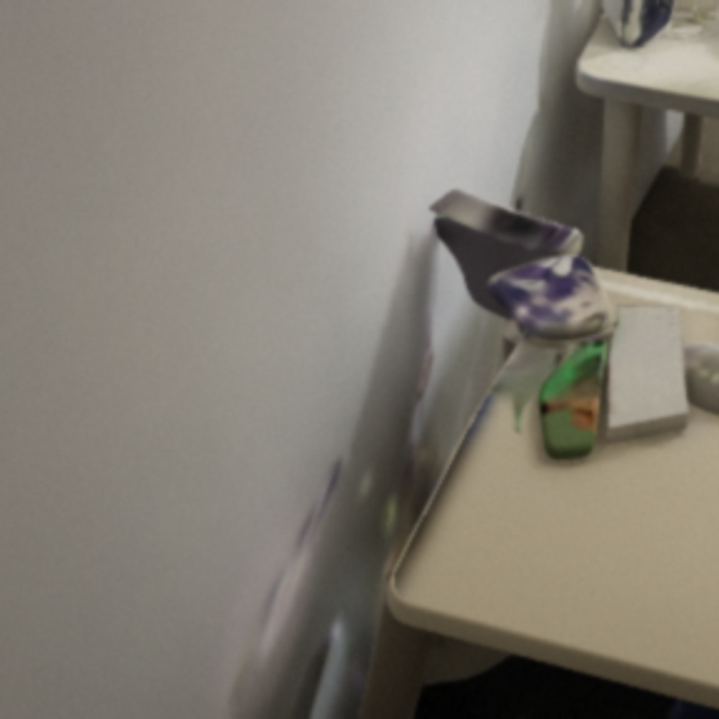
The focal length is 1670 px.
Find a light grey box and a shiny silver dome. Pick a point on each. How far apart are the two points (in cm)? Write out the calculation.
Light grey box: pixel (642, 390), depth: about 213.2 cm
Shiny silver dome: pixel (712, 368), depth: about 215.0 cm
Offset across the image: about 9.6 cm
Depth offset = 215.0 - 213.2 = 1.8 cm
Distance = sqrt(offset across the image^2 + depth offset^2) = sqrt(9.6^2 + 1.8^2) = 9.8 cm
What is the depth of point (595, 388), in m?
2.150
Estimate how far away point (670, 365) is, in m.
2.167
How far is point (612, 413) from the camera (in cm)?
210.2
